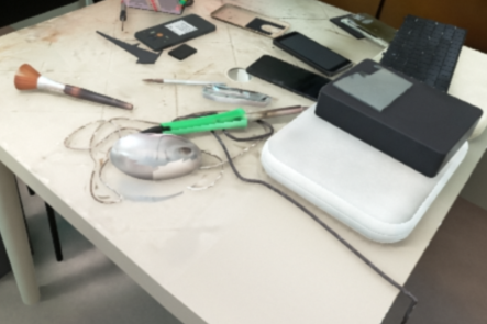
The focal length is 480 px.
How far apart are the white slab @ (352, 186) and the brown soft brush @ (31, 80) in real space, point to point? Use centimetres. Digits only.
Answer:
50.6
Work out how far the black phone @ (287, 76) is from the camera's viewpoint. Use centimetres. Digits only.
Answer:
85.2
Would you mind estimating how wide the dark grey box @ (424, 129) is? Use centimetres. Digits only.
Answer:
18.8
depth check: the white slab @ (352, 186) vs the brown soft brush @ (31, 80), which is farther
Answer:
brown soft brush
